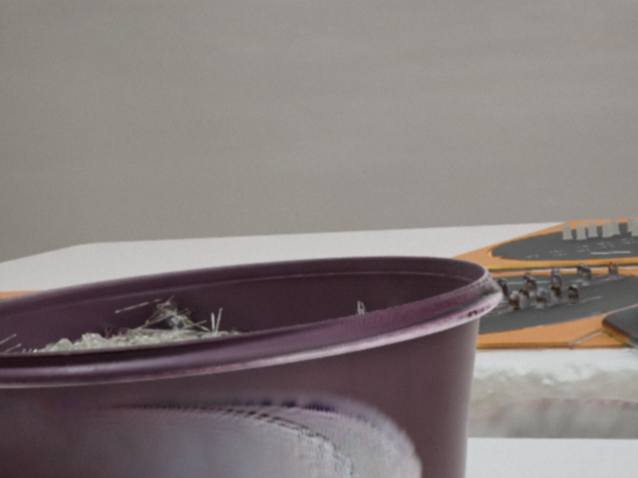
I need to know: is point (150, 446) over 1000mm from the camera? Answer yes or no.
No.
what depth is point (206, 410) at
About 632mm.
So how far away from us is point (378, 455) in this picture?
About 657mm.
